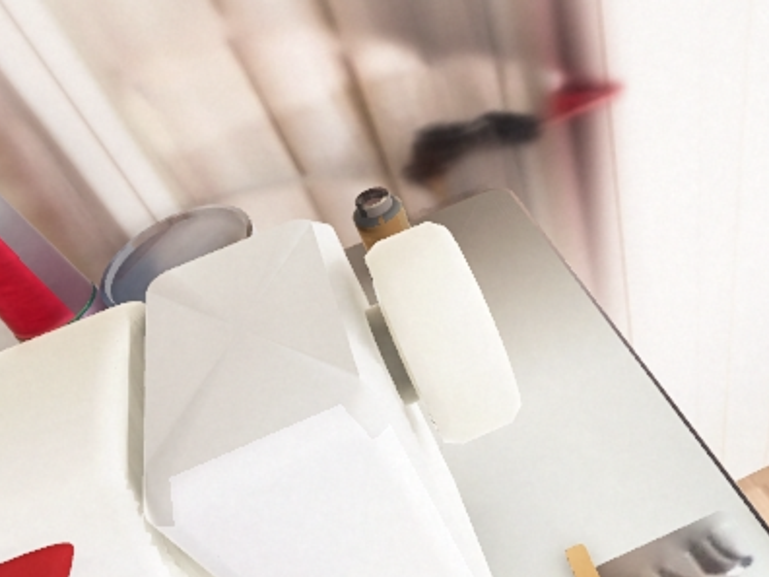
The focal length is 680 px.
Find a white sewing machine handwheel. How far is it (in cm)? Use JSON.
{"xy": [445, 337], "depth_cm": 21.7}
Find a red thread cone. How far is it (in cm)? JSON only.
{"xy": [28, 280], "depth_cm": 44.4}
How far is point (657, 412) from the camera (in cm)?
41.4
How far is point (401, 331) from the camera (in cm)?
21.8
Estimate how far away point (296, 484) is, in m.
0.201
